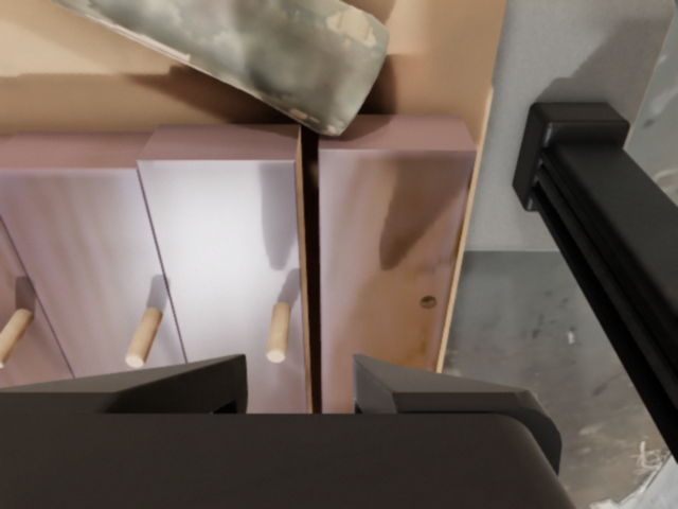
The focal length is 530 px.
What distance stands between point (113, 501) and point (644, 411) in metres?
1.927

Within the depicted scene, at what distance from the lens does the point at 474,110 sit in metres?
0.148

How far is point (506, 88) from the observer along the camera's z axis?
2.716 feet

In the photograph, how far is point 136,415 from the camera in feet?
0.202

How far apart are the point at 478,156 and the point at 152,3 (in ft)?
0.313

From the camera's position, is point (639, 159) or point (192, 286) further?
point (639, 159)

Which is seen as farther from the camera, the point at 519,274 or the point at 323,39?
the point at 519,274

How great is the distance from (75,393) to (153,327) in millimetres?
94

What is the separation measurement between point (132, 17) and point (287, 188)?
5.1 cm

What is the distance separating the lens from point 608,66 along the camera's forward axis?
0.807 meters

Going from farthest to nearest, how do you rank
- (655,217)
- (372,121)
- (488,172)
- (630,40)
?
(488,172) → (630,40) → (655,217) → (372,121)

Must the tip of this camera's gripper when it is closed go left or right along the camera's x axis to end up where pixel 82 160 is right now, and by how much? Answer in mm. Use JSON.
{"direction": "left", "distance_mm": 56}

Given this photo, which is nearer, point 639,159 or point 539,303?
point 639,159

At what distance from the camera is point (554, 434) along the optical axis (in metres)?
0.064

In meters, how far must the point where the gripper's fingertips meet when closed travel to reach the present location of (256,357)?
0.038

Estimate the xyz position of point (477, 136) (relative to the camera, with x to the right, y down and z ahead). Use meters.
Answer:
(0.040, -0.034, 0.153)

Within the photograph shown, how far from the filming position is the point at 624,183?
27.13 inches

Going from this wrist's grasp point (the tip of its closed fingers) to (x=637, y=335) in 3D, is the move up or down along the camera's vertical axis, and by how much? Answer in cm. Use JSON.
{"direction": "down", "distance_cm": 5.0}

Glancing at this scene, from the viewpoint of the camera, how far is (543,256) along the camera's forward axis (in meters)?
1.276

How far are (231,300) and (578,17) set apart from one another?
79.8 cm

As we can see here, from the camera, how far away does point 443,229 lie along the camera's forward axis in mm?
145

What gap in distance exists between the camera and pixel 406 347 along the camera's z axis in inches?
6.84

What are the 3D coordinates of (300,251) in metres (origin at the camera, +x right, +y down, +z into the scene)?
(-0.011, -0.001, 0.152)

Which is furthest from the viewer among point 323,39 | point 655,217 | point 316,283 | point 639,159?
point 639,159

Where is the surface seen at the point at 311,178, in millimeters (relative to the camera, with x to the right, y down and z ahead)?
(-8, -23, 161)

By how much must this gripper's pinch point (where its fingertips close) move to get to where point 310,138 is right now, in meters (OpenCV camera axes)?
(0.002, -0.067, 0.011)

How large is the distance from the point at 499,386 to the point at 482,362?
1514 mm
